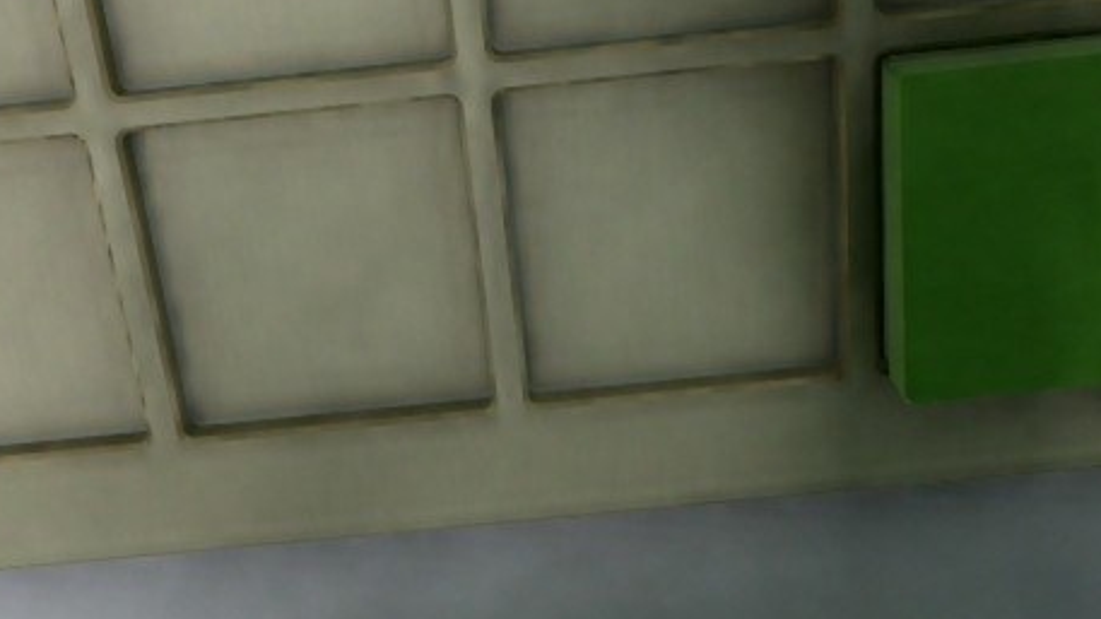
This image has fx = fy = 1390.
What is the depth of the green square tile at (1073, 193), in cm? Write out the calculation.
Actual size ≈ 2.6 cm
Opposite edges: (1058, 43), (1094, 385)
Size in the image = sqrt((1094 - 1058)^2 + (385 - 43)^2) = 344 px
Depth = focal length * actual size / size in the image = 1390 * 2.6 / 344 = 10.5 cm
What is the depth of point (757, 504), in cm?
12.5
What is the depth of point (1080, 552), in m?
0.127
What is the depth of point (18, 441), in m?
0.118
